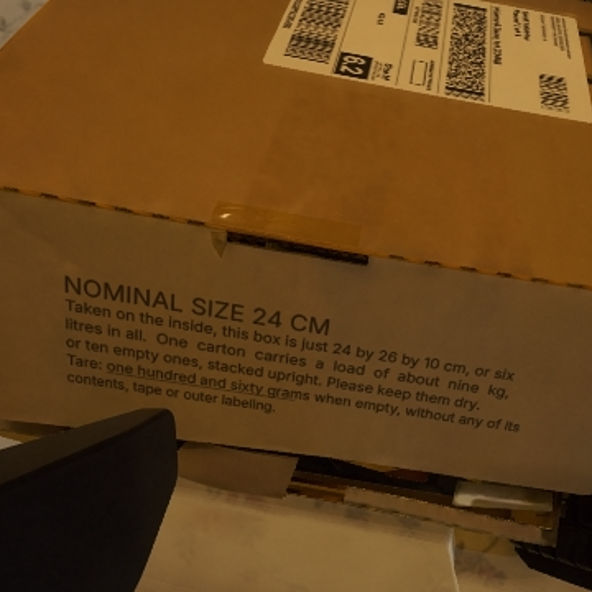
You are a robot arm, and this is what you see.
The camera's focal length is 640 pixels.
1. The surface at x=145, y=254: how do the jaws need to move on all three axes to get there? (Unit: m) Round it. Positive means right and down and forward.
(-0.09, -0.01, 0.14)
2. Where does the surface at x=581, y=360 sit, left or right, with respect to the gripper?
right
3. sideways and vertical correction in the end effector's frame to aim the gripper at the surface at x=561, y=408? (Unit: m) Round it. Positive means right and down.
(0.06, 0.05)
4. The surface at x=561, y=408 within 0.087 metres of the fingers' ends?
no
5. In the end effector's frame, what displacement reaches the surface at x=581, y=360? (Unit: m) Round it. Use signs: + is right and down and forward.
(0.06, 0.03, 0.15)
